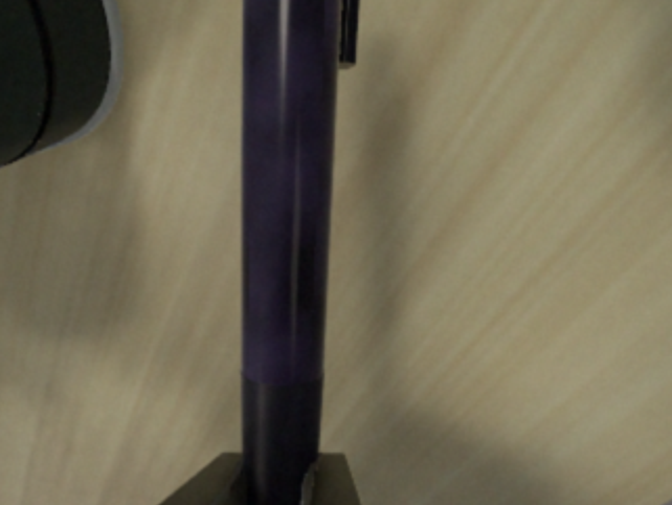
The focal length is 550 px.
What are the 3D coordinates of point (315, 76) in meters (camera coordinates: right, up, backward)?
(-0.003, 0.022, -0.070)

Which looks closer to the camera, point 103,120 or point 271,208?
point 271,208

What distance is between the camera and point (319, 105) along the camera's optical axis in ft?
0.234

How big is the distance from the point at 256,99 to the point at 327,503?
0.050 meters

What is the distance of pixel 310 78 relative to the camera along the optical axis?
0.230ft

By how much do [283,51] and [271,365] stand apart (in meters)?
0.040

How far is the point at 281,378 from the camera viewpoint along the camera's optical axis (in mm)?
74

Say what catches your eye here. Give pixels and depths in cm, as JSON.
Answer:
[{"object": "dark blue pen", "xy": [279, 15], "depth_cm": 6.8}]

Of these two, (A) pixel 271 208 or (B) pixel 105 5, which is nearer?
(A) pixel 271 208

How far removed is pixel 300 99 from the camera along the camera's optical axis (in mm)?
70

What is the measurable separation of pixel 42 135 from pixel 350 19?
4.59 inches

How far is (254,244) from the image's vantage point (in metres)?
0.073

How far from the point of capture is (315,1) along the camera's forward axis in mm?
69

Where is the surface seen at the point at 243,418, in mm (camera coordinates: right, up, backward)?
(-13, -23, -78)

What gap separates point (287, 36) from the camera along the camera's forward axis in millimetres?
69

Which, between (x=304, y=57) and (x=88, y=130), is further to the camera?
(x=88, y=130)

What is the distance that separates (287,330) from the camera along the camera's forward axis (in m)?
0.074
